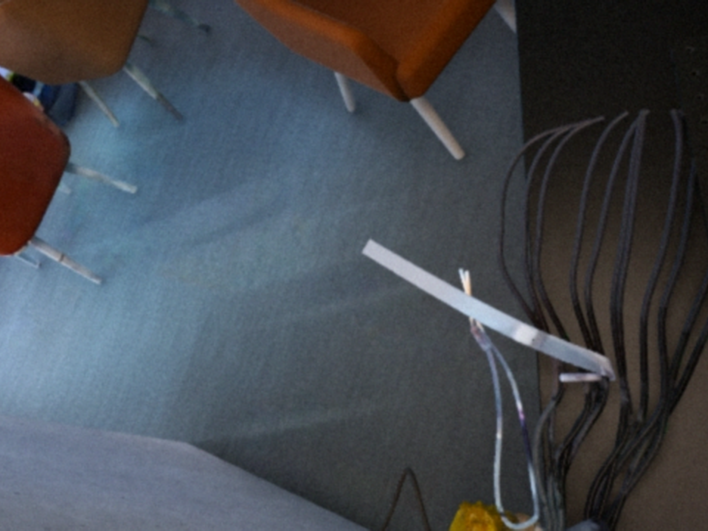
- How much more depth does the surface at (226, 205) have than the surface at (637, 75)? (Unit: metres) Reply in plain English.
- Roughly 1.41m farther from the camera.
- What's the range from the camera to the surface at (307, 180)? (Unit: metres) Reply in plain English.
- Its depth is about 1.85m.
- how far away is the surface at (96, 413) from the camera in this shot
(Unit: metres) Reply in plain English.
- Roughly 1.90m from the viewpoint.
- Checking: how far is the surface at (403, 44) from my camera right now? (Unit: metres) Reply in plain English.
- Roughly 1.27m.
